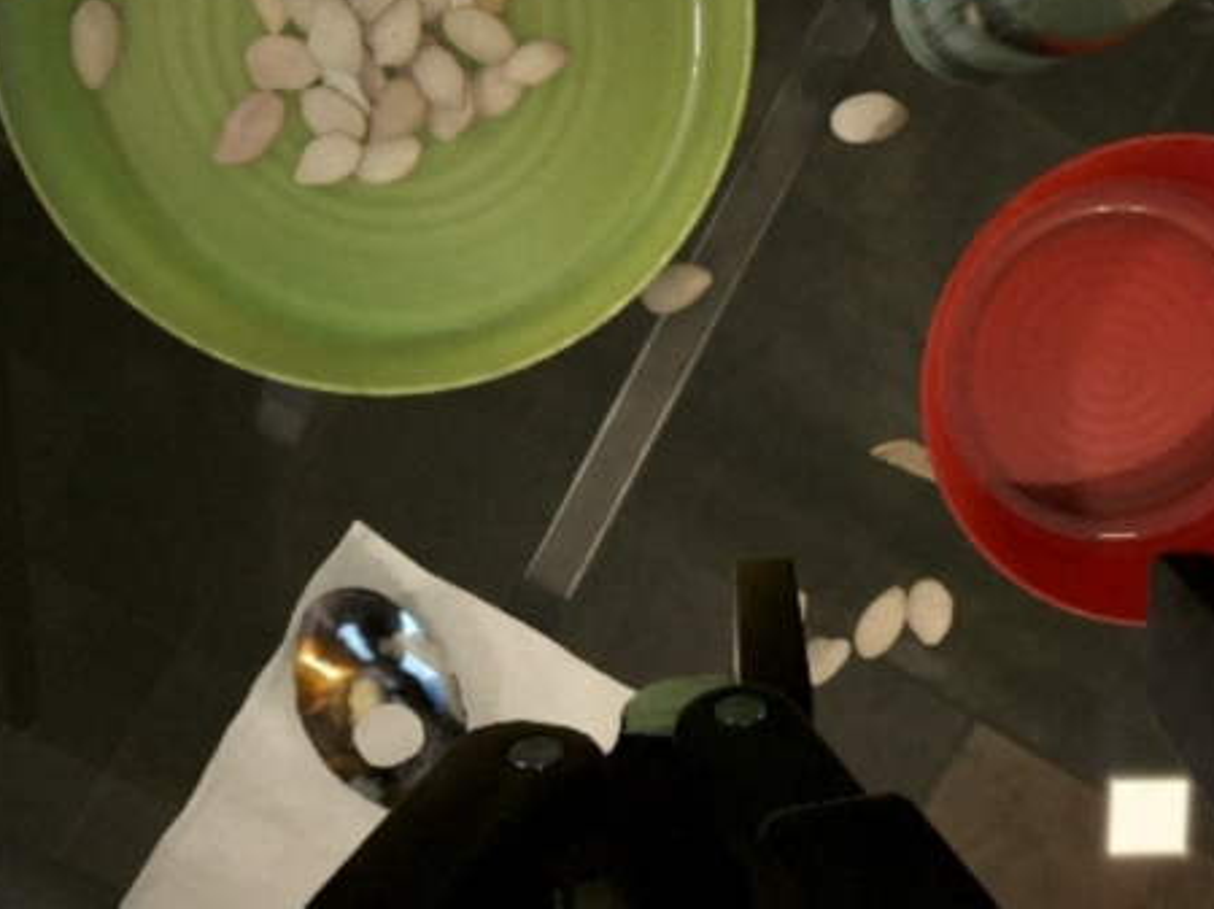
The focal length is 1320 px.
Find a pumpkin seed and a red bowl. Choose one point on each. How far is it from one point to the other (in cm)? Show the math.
Pumpkin seed: at (406, 14), depth ≈ 32.7 cm
Red bowl: at (1048, 384), depth ≈ 35.9 cm
Gap across the image ≈ 19.0 cm
Depth gap = 35.9 − 32.7 = 3.2 cm
Total distance = √(gap across the image² + depth gap²) = √(19.0² + 3.2²) = 19.3 cm
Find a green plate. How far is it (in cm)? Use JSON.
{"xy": [635, 114], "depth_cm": 34.2}
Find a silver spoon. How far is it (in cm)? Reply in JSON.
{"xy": [360, 629], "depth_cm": 34.9}
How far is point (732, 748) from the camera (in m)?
0.112
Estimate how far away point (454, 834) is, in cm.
10.1
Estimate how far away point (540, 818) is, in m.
0.105
